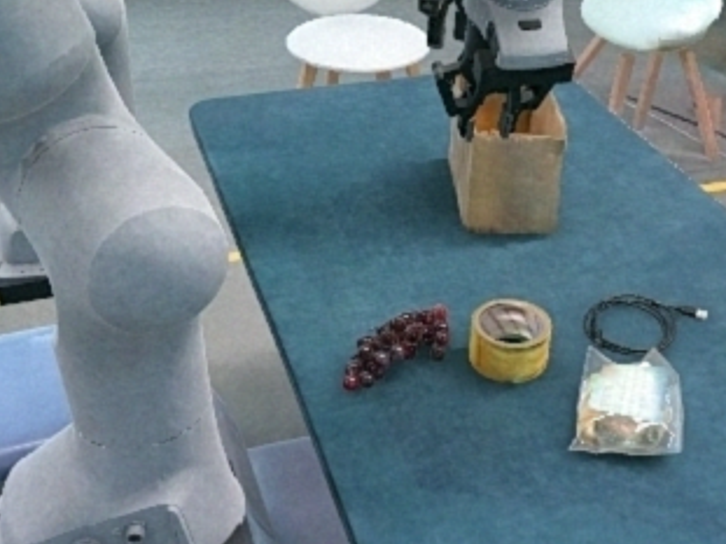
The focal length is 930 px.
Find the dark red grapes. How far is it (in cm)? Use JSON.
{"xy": [374, 346], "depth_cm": 106.9}
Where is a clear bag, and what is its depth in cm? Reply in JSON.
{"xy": [645, 395], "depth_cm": 98.6}
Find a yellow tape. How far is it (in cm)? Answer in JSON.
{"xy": [528, 328], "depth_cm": 111.1}
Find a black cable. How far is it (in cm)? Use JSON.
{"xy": [703, 314], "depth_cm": 118.1}
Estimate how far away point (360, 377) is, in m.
1.036
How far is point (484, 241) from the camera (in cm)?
130.3
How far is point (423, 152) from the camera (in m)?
1.511
